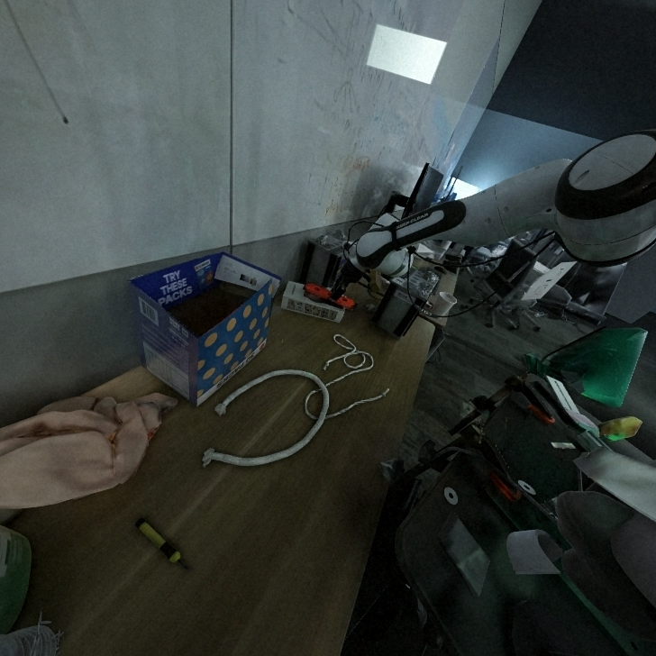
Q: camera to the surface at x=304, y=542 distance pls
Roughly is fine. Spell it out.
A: Thirty-nine centimetres
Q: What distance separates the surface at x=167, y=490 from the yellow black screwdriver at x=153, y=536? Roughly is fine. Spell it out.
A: Six centimetres
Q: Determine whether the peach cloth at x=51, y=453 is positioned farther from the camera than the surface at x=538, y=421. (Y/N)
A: N
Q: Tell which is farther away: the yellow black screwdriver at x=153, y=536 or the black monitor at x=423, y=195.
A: The black monitor
